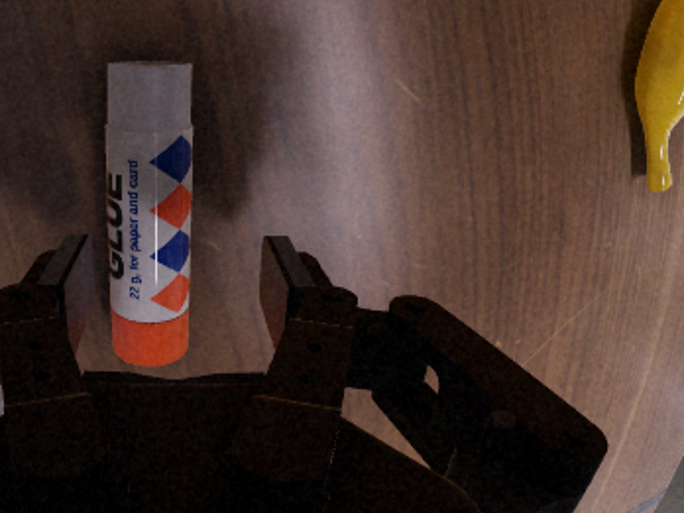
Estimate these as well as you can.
### Depth of the glue stick at (148, 307) from the viewer? Answer in a sentence.
The glue stick at (148, 307) appears at a camera distance of 15.6cm.

### Say which is more distant from the camera: the surface at (533, 71) or the surface at (500, 421). Answer in a sentence.
Of the surface at (533, 71) and the surface at (500, 421), the one sitting further away is the surface at (533, 71).

### Quick one: the surface at (447, 32) nearer the lens than the surface at (22, 26)? Answer yes or no.
no

### please estimate depth for the surface at (95, 156)
Answer in a sentence.
The distance between the camera and the surface at (95, 156) comes out to 15.7cm.

### Figure out whether the surface at (203, 173) or the surface at (561, 362) is nearer the camera. Answer in a sentence.
Of the two, the surface at (561, 362) and the surface at (203, 173), the one nearest the camera is the surface at (203, 173).

